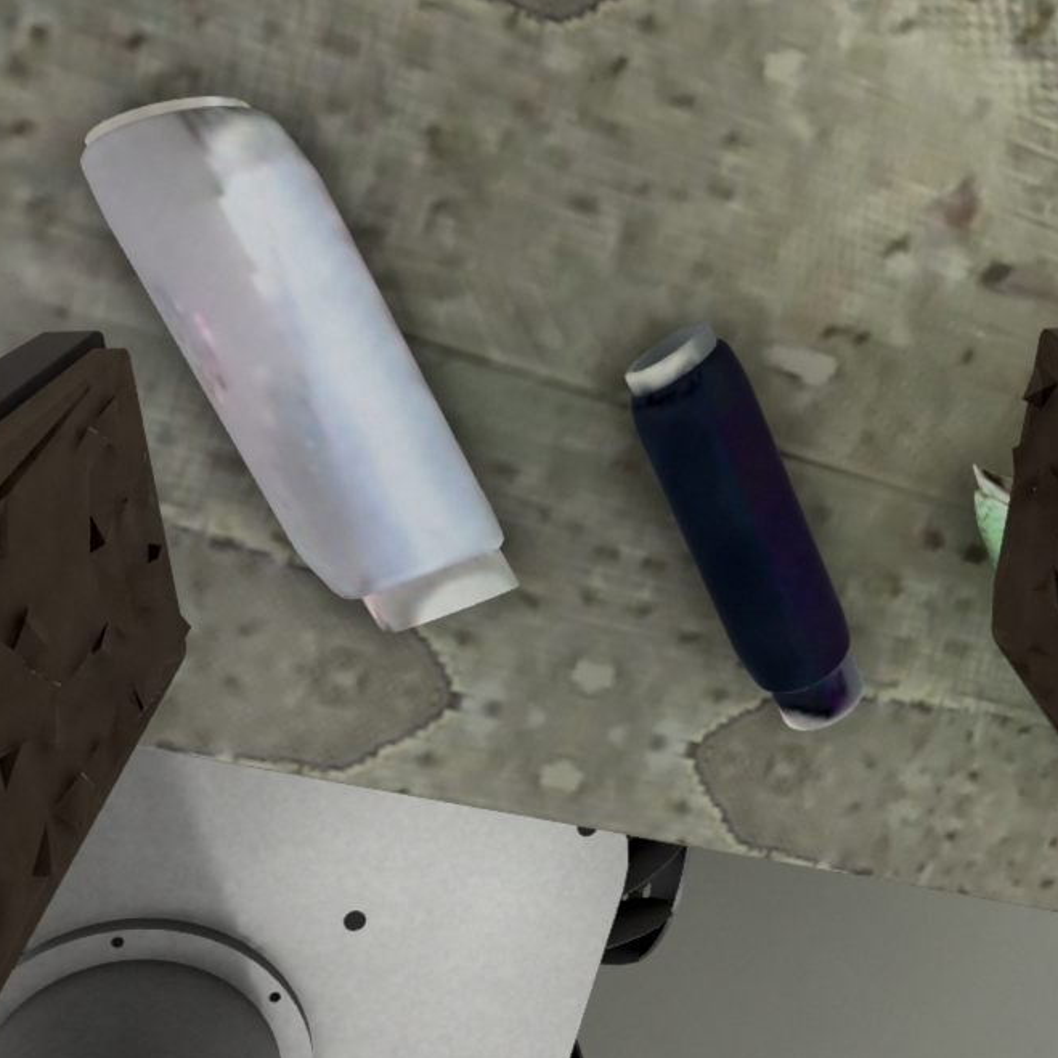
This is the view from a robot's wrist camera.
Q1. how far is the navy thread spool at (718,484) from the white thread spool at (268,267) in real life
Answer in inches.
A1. 2.2 inches

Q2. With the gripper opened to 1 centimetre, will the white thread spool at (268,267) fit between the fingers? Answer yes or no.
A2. No

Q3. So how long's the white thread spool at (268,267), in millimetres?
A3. 62 millimetres

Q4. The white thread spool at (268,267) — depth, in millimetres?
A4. 119 millimetres

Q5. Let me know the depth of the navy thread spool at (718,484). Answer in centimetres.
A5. 13.5 centimetres

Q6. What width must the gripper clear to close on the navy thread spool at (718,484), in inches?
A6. 0.6 inches

